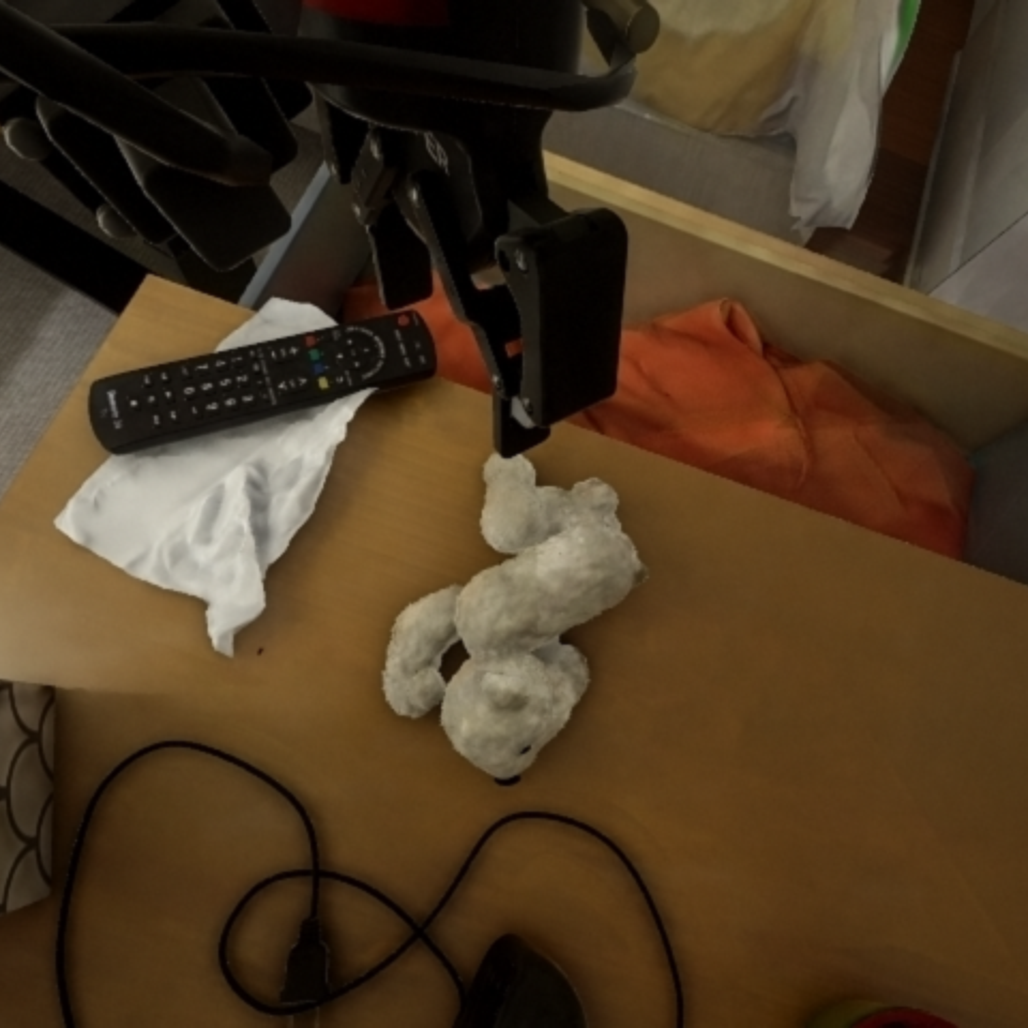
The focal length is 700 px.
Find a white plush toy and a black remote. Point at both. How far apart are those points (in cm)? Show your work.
White plush toy: pixel (493, 712), depth ≈ 36.1 cm
Black remote: pixel (367, 363), depth ≈ 46.5 cm
Difference across the image ≈ 22.3 cm
Depth difference = 46.5 − 36.1 = 10.4 cm
Total distance = √(difference across the image² + depth difference²) = √(22.3² + 10.4²) = 24.6 cm
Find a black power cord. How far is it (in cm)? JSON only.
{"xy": [305, 960], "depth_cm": 36.2}
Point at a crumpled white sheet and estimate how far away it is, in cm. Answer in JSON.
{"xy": [187, 500], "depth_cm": 43.9}
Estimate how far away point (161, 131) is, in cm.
6.5
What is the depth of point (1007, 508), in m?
0.71
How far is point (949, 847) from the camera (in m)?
0.45
